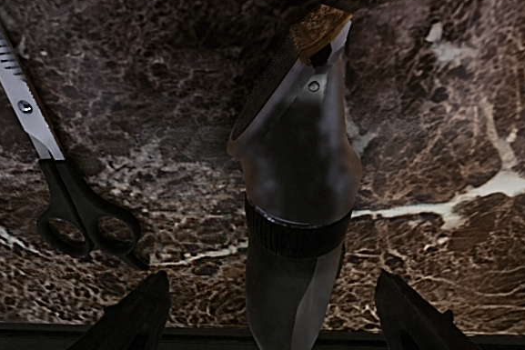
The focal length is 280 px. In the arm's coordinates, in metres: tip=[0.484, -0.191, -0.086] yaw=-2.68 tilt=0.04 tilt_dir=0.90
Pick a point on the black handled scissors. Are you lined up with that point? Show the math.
Black handled scissors: at (74, 206)
Spot straight below the gripper: (271, 271)
Gap right in the image ≈ -0.099 m
Gap up in the image ≈ 0.001 m
Image right, in the arm's axes = (cos(yaw), sin(yaw)) = (cos(-2.68), sin(-2.68)) = (-0.895, -0.445)
Image up, in the arm's axes = (-sin(yaw), cos(yaw)) = (0.445, -0.895)
Move = gap right × image right + gap up × image up = -0.099 × (-0.895, -0.445) + 0.001 × (0.445, -0.895) = (0.089, 0.043) m
Goal = tip + move = (0.484, -0.191) + (0.089, 0.043) = (0.573, -0.148) m
Distance to move = √(0.089² + 0.043²) = 0.099 m
Lined up (within 0.02 m)? 0.099 ≥ 0.02, so no
